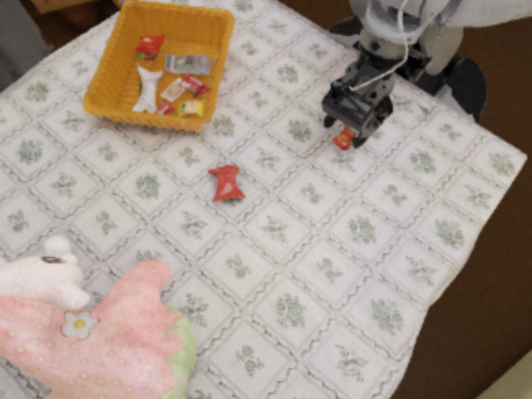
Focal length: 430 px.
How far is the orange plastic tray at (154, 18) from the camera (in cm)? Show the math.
True span ≈ 21.3 cm
Edge pixels: (105, 50), (220, 77)
Apparent span = √((220 − 105)² + (77 − 50)²) = 118 px
Distance = focal length × true span / apparent span = 430 × 21.3 / 118 = 77.6 cm
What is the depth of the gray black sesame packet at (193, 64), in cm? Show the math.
True span ≈ 8.5 cm
Edge pixels: (165, 64), (210, 64)
Apparent span = 210 − 165 = 45 px
Distance = focal length × true span / apparent span = 430 × 8.5 / 45 = 81.2 cm
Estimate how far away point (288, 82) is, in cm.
82.3
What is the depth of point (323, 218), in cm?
68.5
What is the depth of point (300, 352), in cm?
57.9
